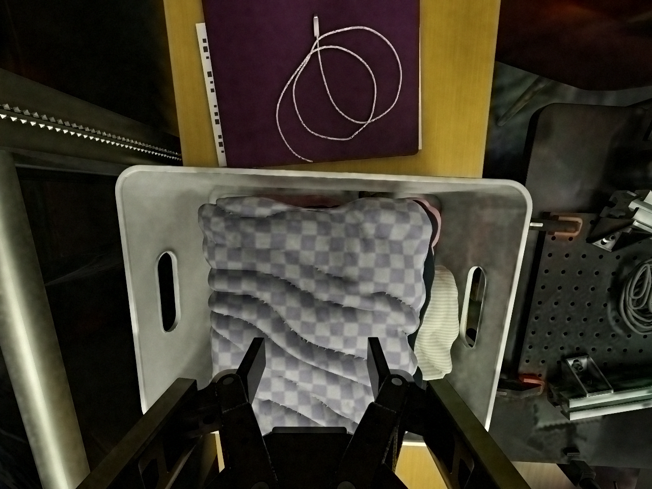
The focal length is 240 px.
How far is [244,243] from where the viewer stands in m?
0.216

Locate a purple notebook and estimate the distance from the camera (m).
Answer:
(246, 72), 0.343 m

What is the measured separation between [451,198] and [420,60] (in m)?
0.198

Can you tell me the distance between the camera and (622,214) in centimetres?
33.9

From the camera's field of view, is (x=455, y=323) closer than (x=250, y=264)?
No

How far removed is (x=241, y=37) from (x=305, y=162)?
0.185 m

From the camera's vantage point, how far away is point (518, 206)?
230 millimetres

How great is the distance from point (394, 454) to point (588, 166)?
0.476m

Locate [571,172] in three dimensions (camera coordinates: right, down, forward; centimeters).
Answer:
(35.6, -10.5, 35.4)

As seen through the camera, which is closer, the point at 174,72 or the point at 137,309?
the point at 137,309

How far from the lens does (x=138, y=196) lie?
0.249 m

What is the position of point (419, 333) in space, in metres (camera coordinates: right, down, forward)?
(0.112, 0.106, 0.292)

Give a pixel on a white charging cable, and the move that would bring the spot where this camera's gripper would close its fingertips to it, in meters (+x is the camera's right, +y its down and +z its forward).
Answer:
(317,35), offset (-0.005, -0.354, 0.156)

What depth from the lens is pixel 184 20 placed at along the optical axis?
34.1 centimetres

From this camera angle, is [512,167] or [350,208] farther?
[512,167]

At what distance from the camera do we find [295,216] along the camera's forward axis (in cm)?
20.6

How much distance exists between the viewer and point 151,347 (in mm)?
276

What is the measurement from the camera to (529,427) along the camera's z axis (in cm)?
43.7

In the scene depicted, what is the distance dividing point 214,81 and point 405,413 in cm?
43.4
